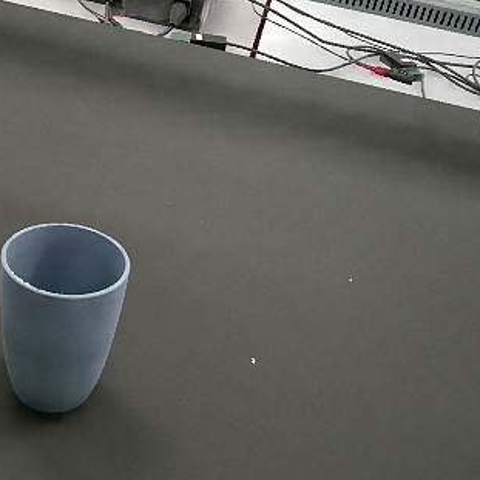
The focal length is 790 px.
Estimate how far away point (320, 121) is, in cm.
98.8
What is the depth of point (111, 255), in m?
0.501
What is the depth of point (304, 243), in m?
0.741
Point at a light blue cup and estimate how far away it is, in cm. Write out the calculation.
Position in the image: (47, 346)
Opposite edges: (64, 223), (64, 410)
Size in pixels = 410 − 223 = 187 px
True size ≈ 12.0 cm
Distance = focal length × true size ÷ size in pixels = 790 × 12.0 ÷ 187 = 50.7 cm
